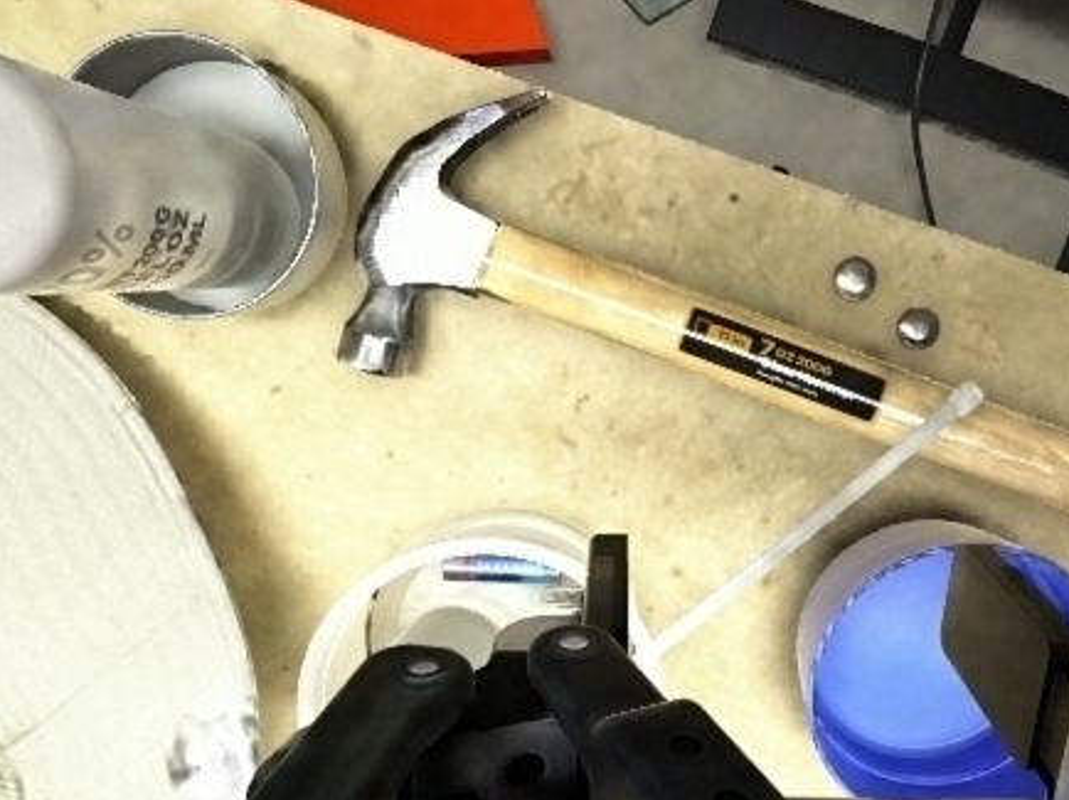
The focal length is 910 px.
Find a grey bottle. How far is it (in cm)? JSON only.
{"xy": [156, 222], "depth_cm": 22.1}
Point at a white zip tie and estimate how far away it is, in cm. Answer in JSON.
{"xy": [964, 397], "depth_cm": 27.5}
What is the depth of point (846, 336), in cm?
33.0
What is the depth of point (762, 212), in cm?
32.0
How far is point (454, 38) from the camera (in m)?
1.081
